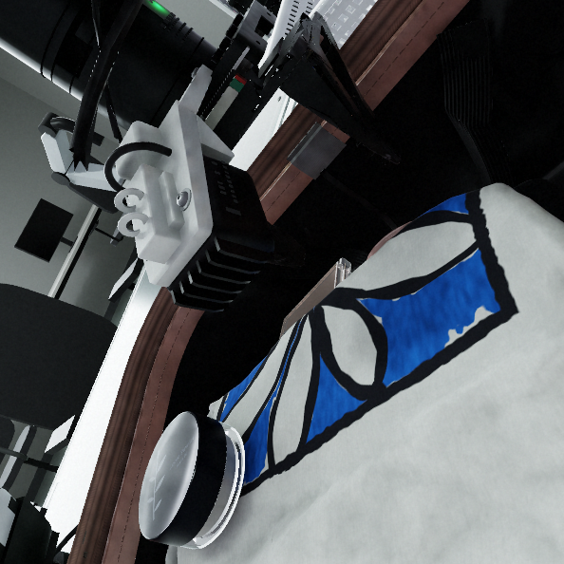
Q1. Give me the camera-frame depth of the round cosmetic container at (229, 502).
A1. 248 millimetres

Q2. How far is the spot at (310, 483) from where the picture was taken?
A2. 216 millimetres

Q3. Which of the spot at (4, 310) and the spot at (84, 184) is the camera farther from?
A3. the spot at (4, 310)

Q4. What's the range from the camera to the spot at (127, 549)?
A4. 323 millimetres

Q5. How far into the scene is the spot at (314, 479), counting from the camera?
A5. 214 millimetres

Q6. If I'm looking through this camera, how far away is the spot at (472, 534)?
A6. 150 millimetres

